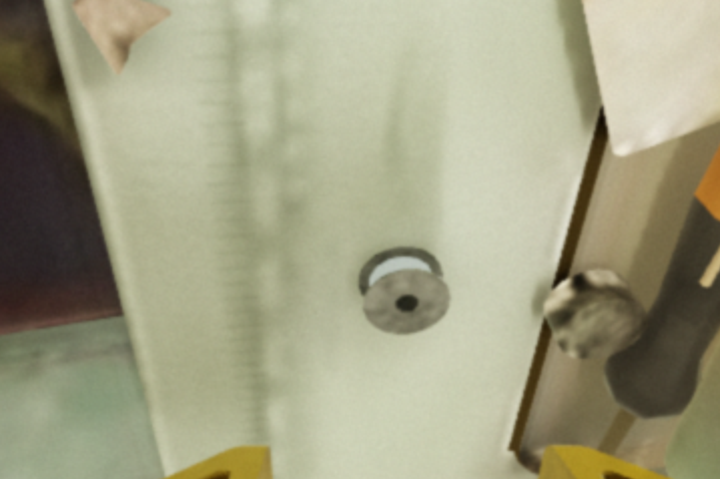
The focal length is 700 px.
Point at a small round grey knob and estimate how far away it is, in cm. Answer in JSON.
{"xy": [604, 305], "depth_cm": 17.2}
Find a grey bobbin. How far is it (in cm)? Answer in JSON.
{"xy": [390, 303], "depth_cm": 17.0}
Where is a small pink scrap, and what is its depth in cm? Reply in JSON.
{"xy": [105, 13], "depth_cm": 12.3}
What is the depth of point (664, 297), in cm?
17.3
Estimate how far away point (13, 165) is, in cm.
64.6
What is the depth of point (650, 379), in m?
0.179
